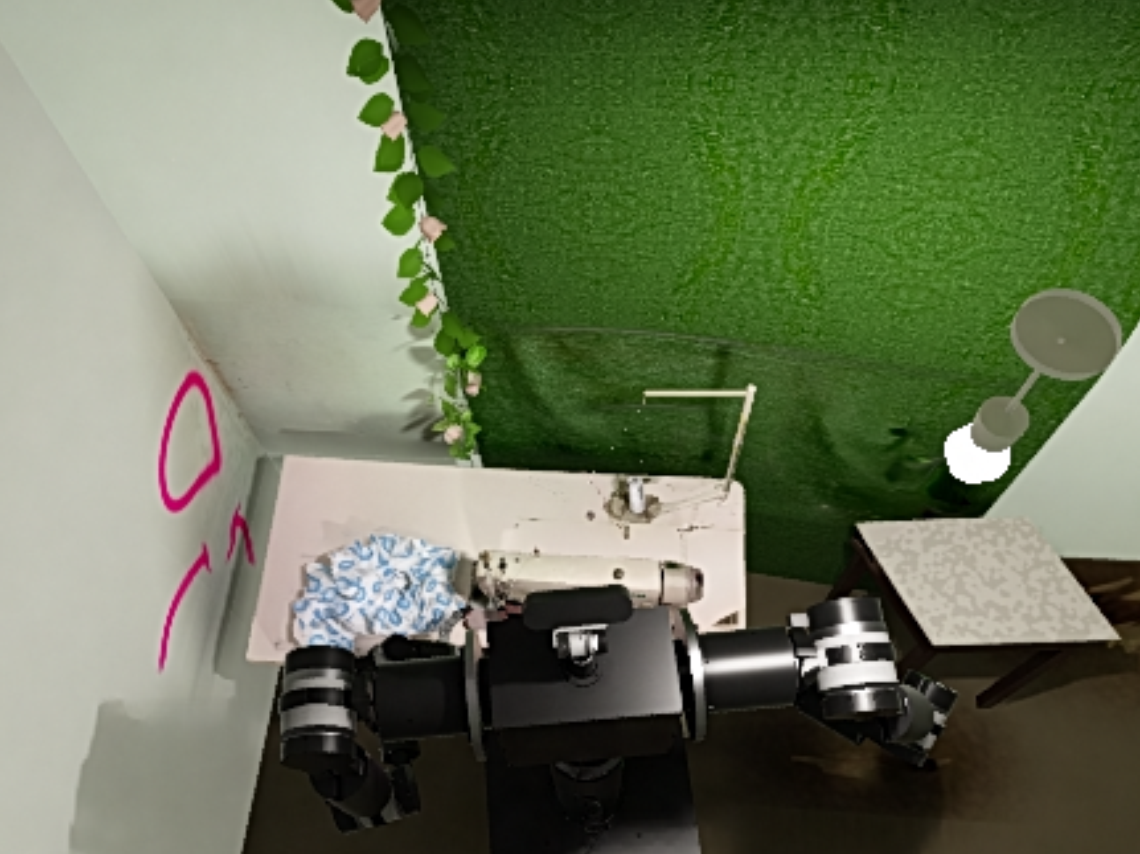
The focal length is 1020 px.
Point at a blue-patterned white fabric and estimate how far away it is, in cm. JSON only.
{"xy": [416, 569], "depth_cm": 257.4}
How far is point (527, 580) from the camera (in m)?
2.34
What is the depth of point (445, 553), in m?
2.61
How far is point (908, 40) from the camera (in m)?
1.51
